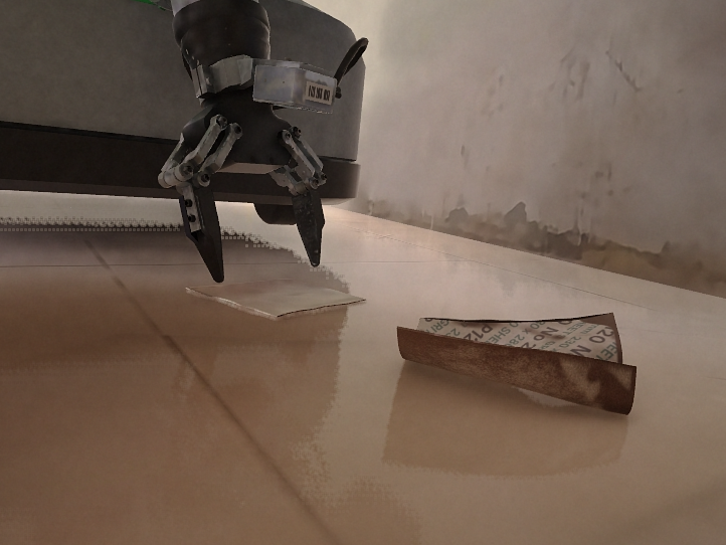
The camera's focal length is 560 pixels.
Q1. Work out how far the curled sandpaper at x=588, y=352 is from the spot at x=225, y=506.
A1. Approximately 18.6 centimeters.

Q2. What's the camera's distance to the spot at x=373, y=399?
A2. Approximately 23.8 centimeters.

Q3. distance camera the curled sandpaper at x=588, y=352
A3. Approximately 26.7 centimeters.

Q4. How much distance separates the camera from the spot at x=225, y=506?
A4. Approximately 15.6 centimeters.

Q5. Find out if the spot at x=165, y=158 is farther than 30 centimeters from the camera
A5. Yes.

